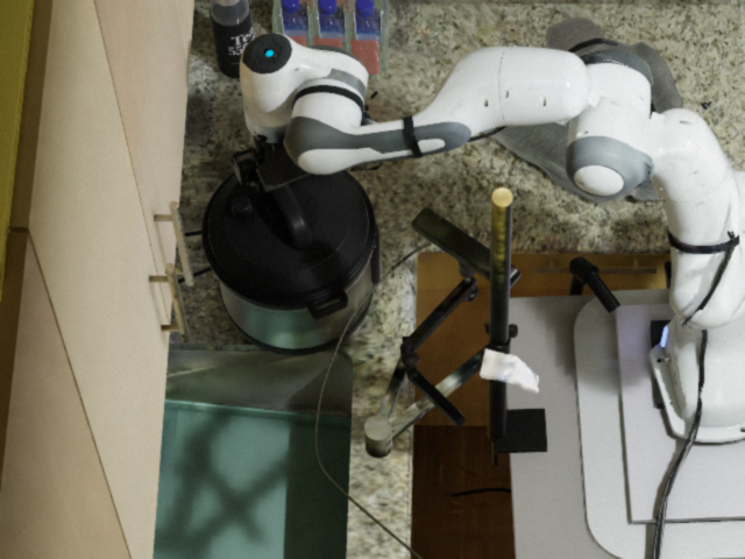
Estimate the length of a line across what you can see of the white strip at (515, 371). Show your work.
Actual size ~ 8.6 cm
Edge pixels: (483, 362), (538, 378)
Size in the image = sqrt((538 - 483)**2 + (378 - 362)**2) = 57 px
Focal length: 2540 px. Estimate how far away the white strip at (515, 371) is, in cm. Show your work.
Depth = focal length * actual size / size in the image = 2540 * 8.6 / 57 = 383.2 cm
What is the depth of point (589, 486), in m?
3.951
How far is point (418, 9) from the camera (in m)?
4.395
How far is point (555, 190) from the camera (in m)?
4.215
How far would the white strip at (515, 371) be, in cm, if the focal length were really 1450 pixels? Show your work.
Depth = focal length * actual size / size in the image = 1450 * 8.6 / 57 = 218.8 cm
